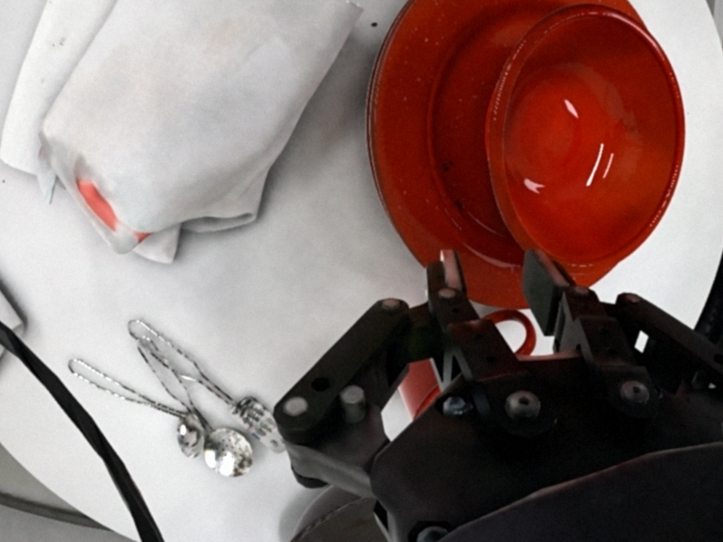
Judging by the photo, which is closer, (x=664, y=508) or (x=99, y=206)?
(x=664, y=508)

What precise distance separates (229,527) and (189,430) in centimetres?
17.9

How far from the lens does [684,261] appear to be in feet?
1.146

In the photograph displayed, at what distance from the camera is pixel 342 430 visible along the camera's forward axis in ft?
0.273

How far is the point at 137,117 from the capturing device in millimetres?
150

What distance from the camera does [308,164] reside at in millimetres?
234

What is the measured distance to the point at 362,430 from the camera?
0.083 metres

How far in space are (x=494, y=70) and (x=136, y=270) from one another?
0.886 feet

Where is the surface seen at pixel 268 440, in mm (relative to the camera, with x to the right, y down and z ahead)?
(-83, 148, 315)

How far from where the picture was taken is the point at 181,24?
0.139 meters

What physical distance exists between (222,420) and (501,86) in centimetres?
31.2

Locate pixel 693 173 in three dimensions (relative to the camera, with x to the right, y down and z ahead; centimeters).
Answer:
(35.3, -10.8, 30.1)

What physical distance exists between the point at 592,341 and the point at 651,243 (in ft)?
1.117

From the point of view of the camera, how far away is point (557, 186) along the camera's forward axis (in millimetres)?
250

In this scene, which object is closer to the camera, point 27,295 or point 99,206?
point 99,206

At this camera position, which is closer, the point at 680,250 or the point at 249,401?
the point at 249,401

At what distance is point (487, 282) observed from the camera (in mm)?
256
